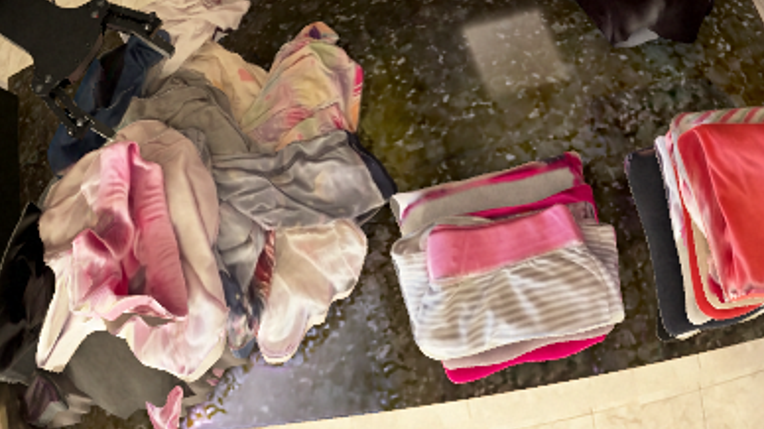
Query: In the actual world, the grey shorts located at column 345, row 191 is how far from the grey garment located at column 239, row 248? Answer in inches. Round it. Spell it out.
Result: Six inches
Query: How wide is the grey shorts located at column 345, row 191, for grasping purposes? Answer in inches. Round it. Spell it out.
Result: Four inches
